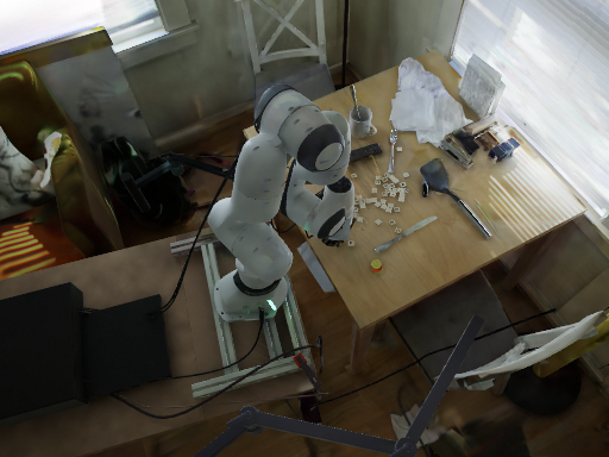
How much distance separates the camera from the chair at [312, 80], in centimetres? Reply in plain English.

It's about 245 cm away.

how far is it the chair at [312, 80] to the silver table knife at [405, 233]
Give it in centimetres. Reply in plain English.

About 114 cm apart.

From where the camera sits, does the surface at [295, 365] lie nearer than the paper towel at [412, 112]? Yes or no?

Yes.

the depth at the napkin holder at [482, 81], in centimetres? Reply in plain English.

178 cm or so.

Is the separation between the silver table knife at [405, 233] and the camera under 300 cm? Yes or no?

Yes.

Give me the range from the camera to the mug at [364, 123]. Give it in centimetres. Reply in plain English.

Maybe 178 cm.

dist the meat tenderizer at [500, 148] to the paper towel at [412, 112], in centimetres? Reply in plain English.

It comes to 35 cm.

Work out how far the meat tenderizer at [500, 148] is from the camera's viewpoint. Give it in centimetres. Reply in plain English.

176 cm from the camera.

